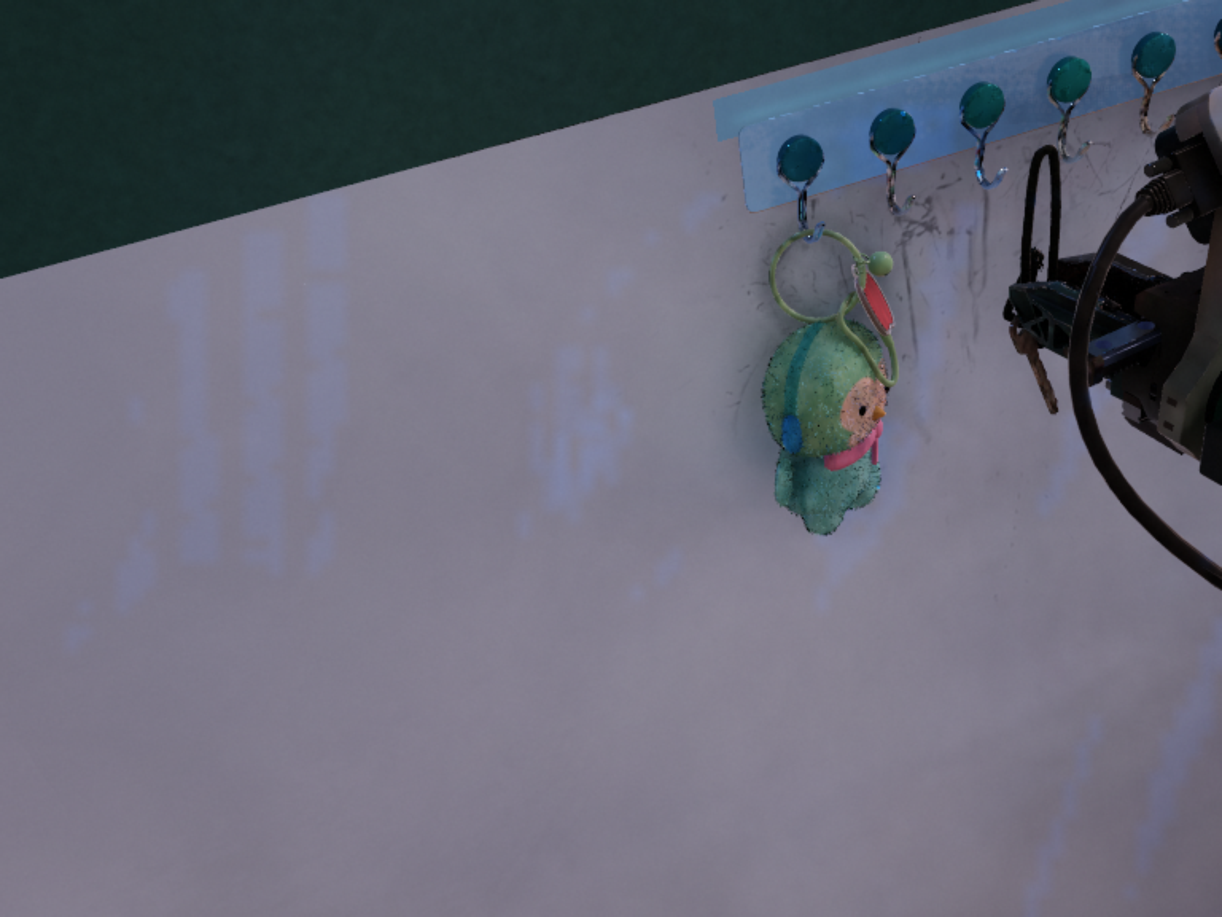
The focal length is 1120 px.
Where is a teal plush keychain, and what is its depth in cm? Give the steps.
Position in the image: (801, 400)
Edges: (765, 379), (891, 386)
Size in pixels = √((891 − 765)² + (386 − 379)²) = 126 px
True size ≈ 5.9 cm
Depth = focal length × true size ÷ size in pixels = 1120 × 5.9 ÷ 126 = 52.4 cm
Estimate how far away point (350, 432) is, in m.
0.50
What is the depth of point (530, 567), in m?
0.56
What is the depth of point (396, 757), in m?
0.60
